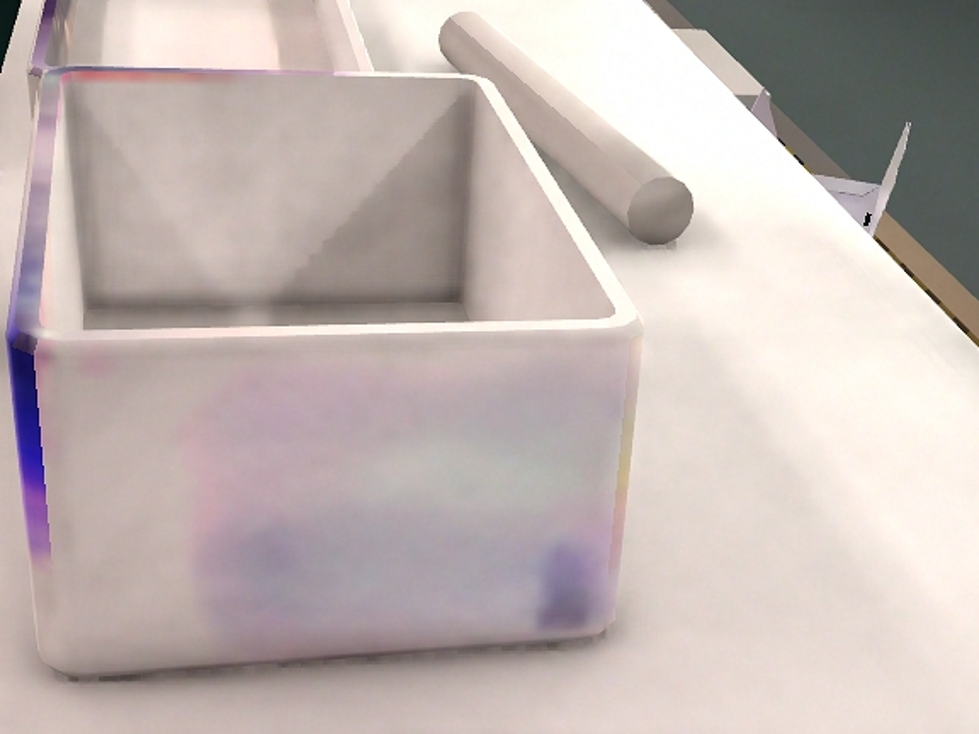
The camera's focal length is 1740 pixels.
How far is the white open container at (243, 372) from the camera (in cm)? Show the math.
Physical size ≈ 13.9 cm
Edges: (8, 372), (638, 372)
Apparent size = 638 − 8 = 630 px
Depth = focal length × physical size / apparent size = 1740 × 13.9 / 630 = 38.4 cm
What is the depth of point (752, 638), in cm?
45.1
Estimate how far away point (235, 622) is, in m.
0.409
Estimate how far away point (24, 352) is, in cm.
36.9
